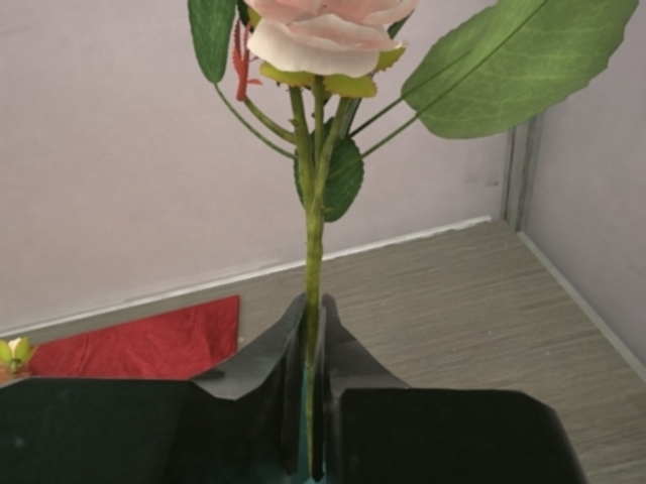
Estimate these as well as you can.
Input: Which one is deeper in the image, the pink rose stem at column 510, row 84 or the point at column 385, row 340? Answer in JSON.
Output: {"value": "point at column 385, row 340"}
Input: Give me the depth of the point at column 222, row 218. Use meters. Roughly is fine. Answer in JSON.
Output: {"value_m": 0.55}
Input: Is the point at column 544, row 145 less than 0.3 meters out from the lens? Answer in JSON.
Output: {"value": false}
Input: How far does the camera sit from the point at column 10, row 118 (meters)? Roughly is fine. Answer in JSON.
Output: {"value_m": 0.43}
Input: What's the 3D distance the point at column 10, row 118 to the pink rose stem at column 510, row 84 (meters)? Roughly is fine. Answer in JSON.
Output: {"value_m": 0.53}
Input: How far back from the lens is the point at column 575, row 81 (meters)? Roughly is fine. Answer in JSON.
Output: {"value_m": 0.09}
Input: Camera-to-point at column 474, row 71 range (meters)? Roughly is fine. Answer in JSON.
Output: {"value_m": 0.10}
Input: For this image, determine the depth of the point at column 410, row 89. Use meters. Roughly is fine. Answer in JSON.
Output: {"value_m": 0.11}
